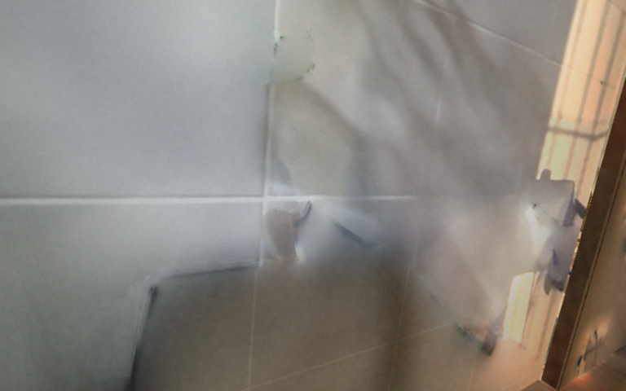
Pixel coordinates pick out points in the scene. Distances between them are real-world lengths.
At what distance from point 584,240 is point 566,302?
25.8 centimetres

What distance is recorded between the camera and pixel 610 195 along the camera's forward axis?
1.004m

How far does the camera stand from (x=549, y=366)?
3.815 ft

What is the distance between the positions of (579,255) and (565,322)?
280mm

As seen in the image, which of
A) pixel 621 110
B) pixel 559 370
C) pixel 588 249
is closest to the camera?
pixel 621 110

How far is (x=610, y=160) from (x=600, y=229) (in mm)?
248

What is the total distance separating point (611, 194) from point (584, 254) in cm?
23.9

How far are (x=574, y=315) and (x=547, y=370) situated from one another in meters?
0.274

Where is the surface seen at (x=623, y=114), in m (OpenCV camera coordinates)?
(1.076, -0.281, 0.976)

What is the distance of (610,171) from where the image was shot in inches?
39.55

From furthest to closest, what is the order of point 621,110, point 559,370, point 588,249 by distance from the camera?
point 559,370 > point 588,249 > point 621,110

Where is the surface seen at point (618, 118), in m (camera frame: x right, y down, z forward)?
(1.070, -0.270, 0.987)

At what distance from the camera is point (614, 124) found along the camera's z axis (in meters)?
0.996

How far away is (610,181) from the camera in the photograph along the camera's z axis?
3.296ft

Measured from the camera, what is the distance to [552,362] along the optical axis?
115.5cm

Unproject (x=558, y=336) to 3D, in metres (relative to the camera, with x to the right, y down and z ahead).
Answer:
(0.992, 0.568, 1.136)

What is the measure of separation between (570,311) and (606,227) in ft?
1.163

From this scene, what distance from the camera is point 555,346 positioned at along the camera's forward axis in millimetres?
1146

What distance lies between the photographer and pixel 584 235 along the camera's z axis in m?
1.065

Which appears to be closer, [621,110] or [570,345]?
[621,110]

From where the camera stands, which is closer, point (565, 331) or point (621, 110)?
point (621, 110)

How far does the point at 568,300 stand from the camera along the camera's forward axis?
1108mm

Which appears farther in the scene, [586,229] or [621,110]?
[586,229]
